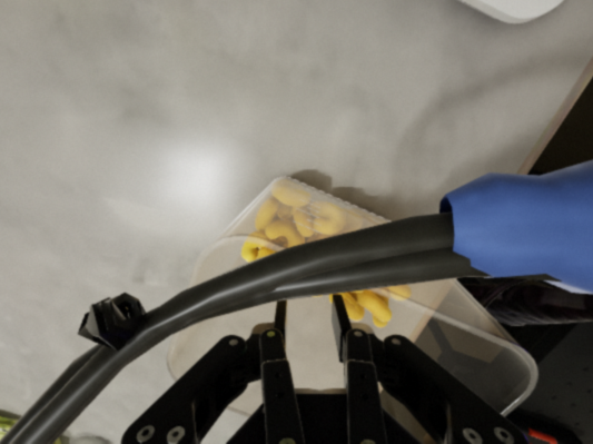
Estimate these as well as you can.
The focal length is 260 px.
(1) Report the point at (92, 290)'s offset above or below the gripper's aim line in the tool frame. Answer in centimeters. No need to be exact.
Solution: Down by 6 cm
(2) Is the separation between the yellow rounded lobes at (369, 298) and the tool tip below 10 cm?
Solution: Yep
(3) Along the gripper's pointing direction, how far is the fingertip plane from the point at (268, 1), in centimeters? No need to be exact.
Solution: 7 cm
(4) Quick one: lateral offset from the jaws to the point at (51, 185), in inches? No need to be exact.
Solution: Left by 10 in
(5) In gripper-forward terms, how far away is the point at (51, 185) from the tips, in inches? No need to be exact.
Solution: 4 in
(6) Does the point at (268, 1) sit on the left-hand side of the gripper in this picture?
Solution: Yep
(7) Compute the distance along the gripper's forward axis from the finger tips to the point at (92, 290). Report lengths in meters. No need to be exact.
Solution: 0.12 m
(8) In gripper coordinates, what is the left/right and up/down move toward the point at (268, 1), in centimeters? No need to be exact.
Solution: Left by 3 cm; up by 22 cm
